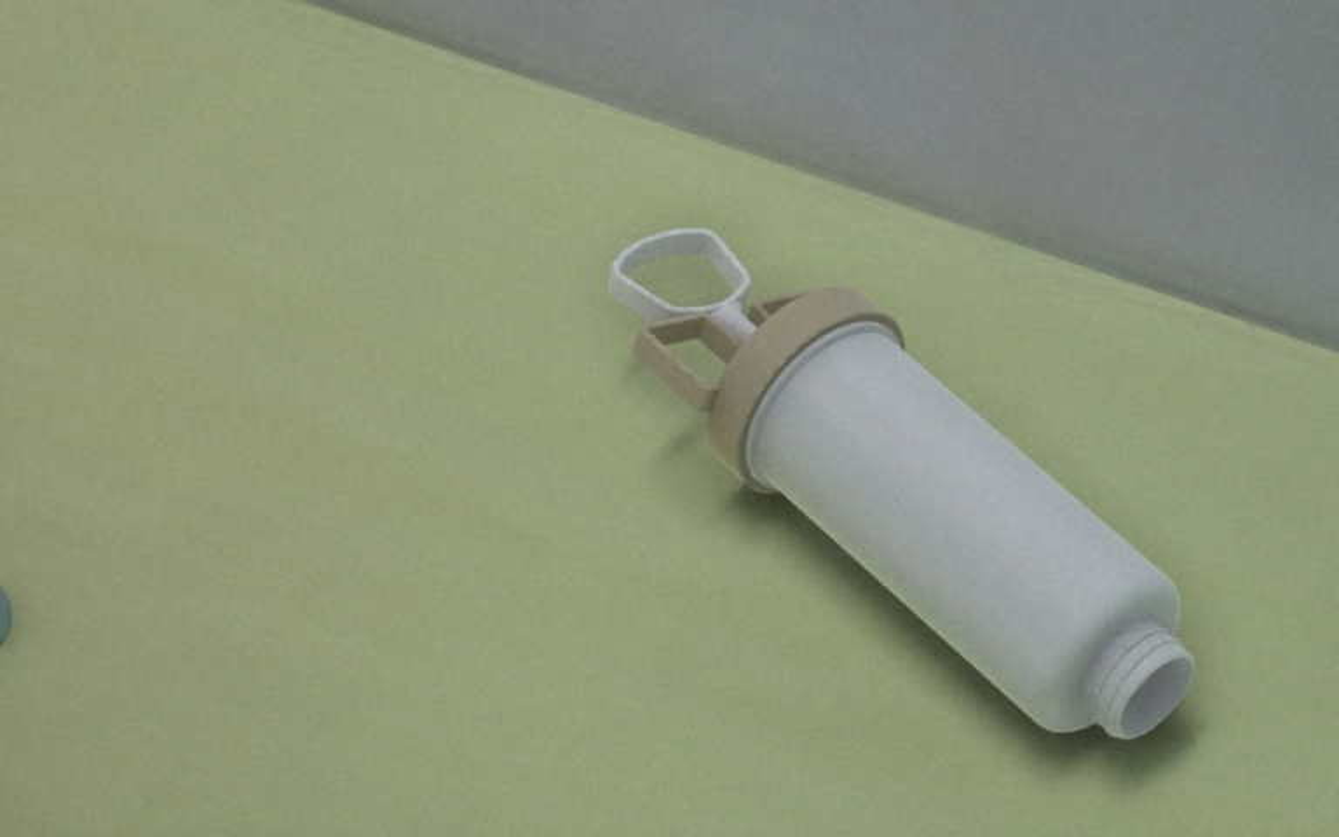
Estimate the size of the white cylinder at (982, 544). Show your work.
Actual span ≈ 11.5 cm
Opposite edges: (784, 369), (1169, 711)
Apparent span = √((1169 - 784)² + (711 - 369)²) = 515 px
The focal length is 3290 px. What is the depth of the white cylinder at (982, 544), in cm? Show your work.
Distance from the camera = focal length · actual span / apparent span = 3290 · 11.5 / 515 = 73.5 cm
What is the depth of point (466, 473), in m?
0.787
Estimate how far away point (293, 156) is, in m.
0.871
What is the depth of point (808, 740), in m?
0.725
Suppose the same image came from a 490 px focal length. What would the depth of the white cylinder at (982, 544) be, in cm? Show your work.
Distance from the camera = focal length · actual span / apparent span = 490 · 11.5 / 515 = 10.9 cm
